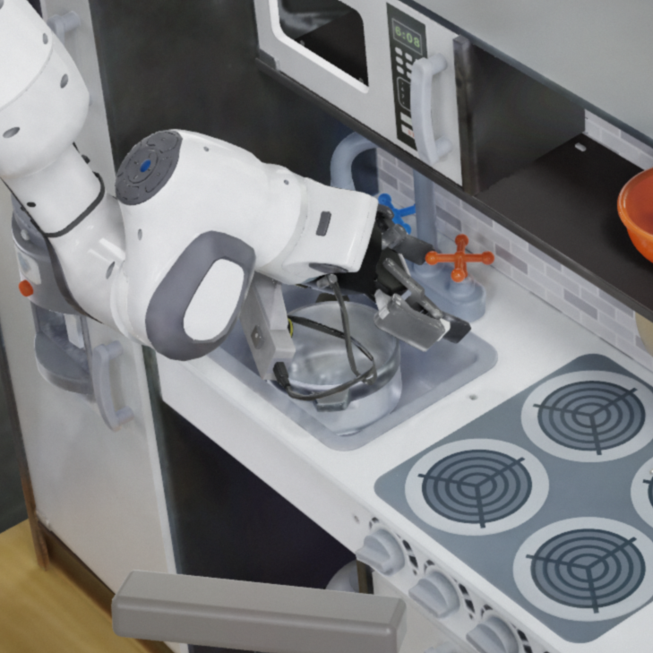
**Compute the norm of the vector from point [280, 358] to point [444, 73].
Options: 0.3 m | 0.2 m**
0.3 m

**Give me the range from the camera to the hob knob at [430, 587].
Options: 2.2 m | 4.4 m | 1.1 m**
2.2 m

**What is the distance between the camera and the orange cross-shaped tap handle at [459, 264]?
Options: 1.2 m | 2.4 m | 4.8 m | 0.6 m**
2.4 m

